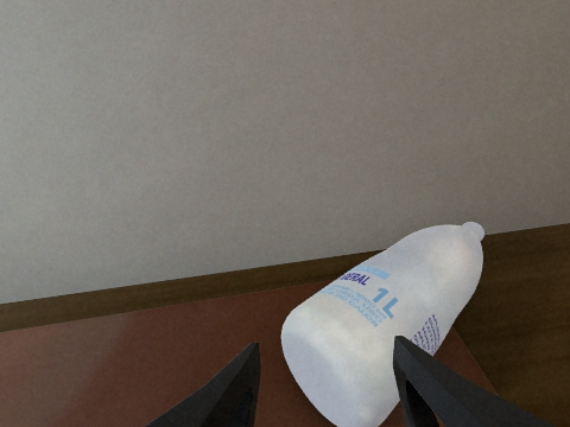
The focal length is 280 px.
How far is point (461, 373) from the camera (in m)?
0.214
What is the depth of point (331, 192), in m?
0.352
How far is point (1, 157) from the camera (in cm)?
29.6
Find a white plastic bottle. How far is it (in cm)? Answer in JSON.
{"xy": [431, 292], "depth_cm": 19.2}
